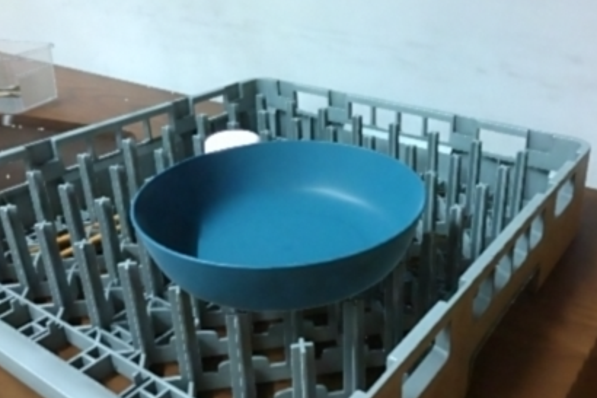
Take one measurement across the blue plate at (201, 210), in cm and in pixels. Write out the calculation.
Actual span: about 18.9 cm
Edges: (134, 225), (417, 225)
Span in the image = 417 - 134 = 283 px
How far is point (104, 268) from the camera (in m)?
0.582
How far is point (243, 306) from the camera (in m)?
0.353
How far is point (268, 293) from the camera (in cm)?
34.0
